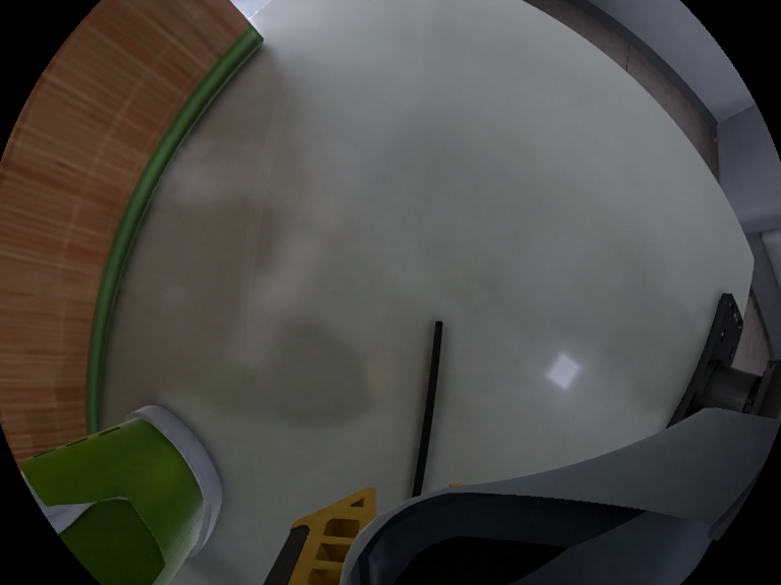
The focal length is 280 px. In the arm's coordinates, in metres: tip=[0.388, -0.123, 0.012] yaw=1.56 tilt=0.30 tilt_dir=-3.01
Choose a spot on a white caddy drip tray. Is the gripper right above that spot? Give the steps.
White caddy drip tray: at (190, 455)
Spot straight below the gripper: (409, 417)
Error right in the image ≈ -0.161 m
Error up in the image ≈ -0.046 m
Image right, in the arm's axes = (cos(yaw), sin(yaw)) = (cos(1.56), sin(1.56)) = (0.011, 1.000)
Image up, in the arm's axes = (-sin(yaw), cos(yaw)) = (-1.000, 0.011)
Move = error right · image right + error up · image up = -0.161 · (0.011, 1.000) + (-0.046) · (-1.000, 0.011) = (0.044, -0.162) m
Target = tip + move = (0.388, -0.123) + (0.044, -0.162) = (0.432, -0.285) m
Distance to move = √(0.044² + (-0.162)²) = 0.168 m
Lined up (within 0.02 m)? 0.168 ≥ 0.02, so no
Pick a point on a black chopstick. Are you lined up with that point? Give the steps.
Black chopstick: at (430, 393)
Spot straight below the gripper: (409, 417)
Error right in the image ≈ 0.012 m
Error up in the image ≈ 0.019 m
Image right, in the arm's axes = (cos(yaw), sin(yaw)) = (cos(1.56), sin(1.56)) = (0.011, 1.000)
Image up, in the arm's axes = (-sin(yaw), cos(yaw)) = (-1.000, 0.011)
Move = error right · image right + error up · image up = 0.012 · (0.011, 1.000) + 0.019 · (-1.000, 0.011) = (-0.019, 0.012) m
Target = tip + move = (0.388, -0.123) + (-0.019, 0.012) = (0.369, -0.111) m
Distance to move = √((-0.019)² + 0.012²) = 0.022 m
Lined up (within 0.02 m)? 0.022 ≥ 0.02, so no
